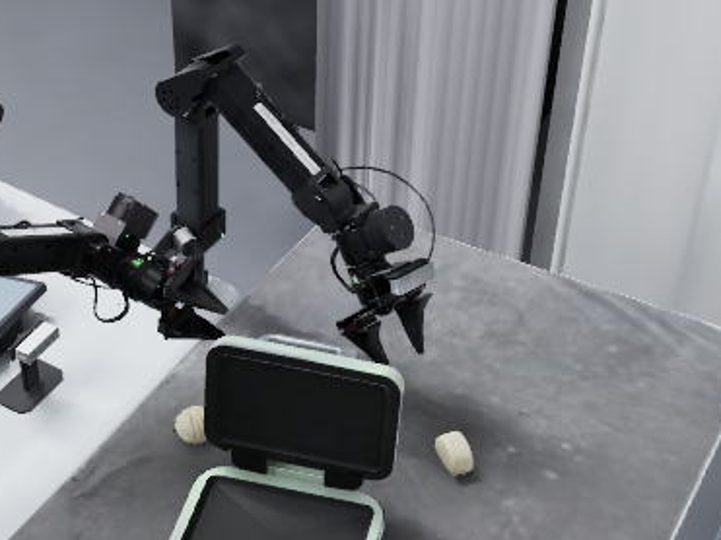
[INFO] the spot at pixel (667, 379) depth estimate: 2.3 m.
[INFO] depth to the spot at pixel (201, 239): 2.3 m.
[INFO] the spot at pixel (521, 416) camera depth: 2.2 m.
[INFO] farther from lens, the spot at pixel (243, 389) or the spot at pixel (525, 346): The spot at pixel (525, 346).
[INFO] the spot at pixel (372, 309) observed depth: 2.1 m.
[INFO] range to the spot at pixel (652, 397): 2.2 m.
